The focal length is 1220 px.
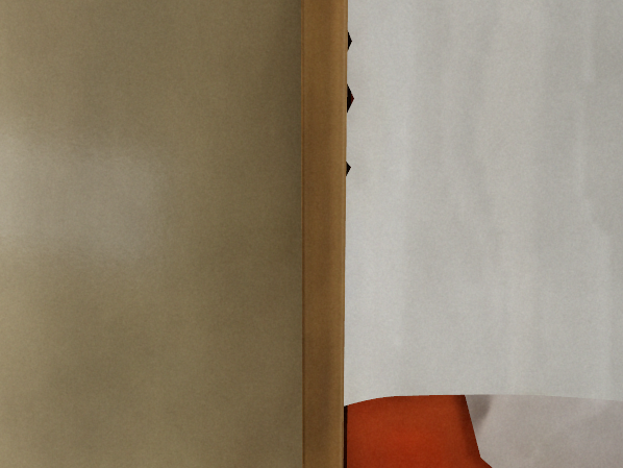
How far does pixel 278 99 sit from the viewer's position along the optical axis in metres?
0.253

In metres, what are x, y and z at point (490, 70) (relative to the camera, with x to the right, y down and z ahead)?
(0.035, -0.032, 0.238)

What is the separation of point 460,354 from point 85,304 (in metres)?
0.082

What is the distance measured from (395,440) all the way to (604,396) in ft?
0.152

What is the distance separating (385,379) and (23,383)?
0.271 feet

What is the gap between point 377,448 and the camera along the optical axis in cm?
26.9

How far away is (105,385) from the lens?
0.274 m

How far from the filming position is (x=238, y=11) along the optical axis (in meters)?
0.247

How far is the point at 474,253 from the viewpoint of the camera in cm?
25.0

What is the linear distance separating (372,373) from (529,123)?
0.060 meters

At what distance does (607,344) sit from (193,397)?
9.2 cm

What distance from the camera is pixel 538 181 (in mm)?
246

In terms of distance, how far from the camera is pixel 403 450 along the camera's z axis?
0.269 metres

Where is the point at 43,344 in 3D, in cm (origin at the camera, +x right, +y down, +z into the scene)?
(-6.0, 2.5, 27.1)

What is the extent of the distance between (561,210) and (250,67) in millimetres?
70

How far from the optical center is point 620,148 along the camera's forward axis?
0.244 metres

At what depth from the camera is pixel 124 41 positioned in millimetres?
249

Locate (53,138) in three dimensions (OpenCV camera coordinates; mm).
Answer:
(-54, -20, 255)
